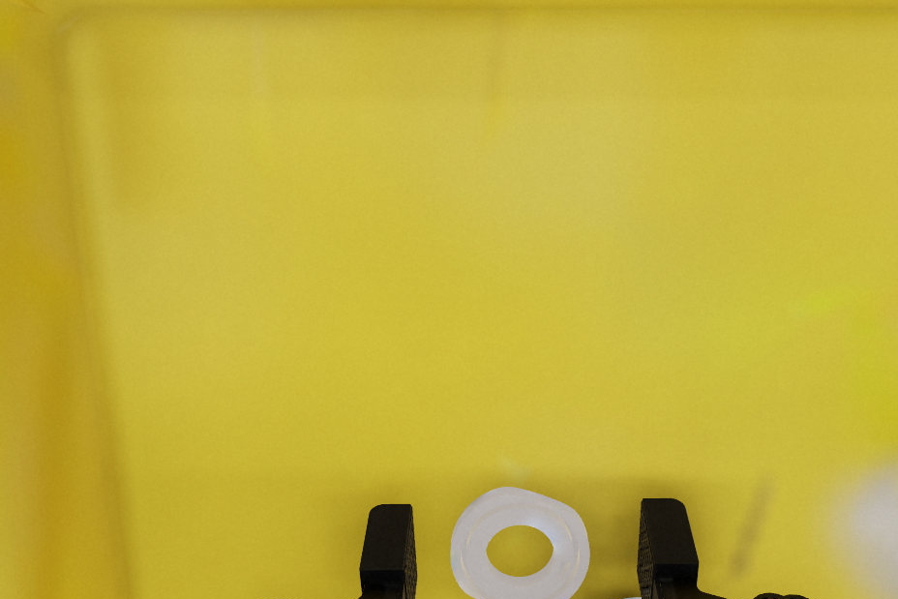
Question for the scene: gripper goes 3 centimetres ahead in its facing direction — is the spot at column 294, row 350 still beyond it? Write 1 for yes and 0 for no.
=> 0
Going 4.3 centimetres along the direction the fingers point: short of the spot at column 158, row 294 still? Write 1 for yes and 0 for no.
=> 0
Determine whether the gripper is lined up with the spot at column 158, row 294 to a tolerance of 3.3 centimetres. Write 1 for yes and 0 for no.
=> 0
how much do i slide the jaws over and up or down so they're lined up on the white washer
Reply in plain English.
=> Translate 1.2 centimetres to the left and 0.7 centimetres down.
Looking at this wrist-camera photo, should the end effector go up or down to be pointed right at the spot at column 294, row 350? Reply in plain English.
=> That's a move up.
In the direction the gripper is pointing, how far off is the white washer? Reply in plain English.
=> Around 0.6 centimetres to go.
Is the spot at column 294, row 350 positioned to the left or right of the gripper in this frame? Reply in plain English.
=> Going by the photo, left.
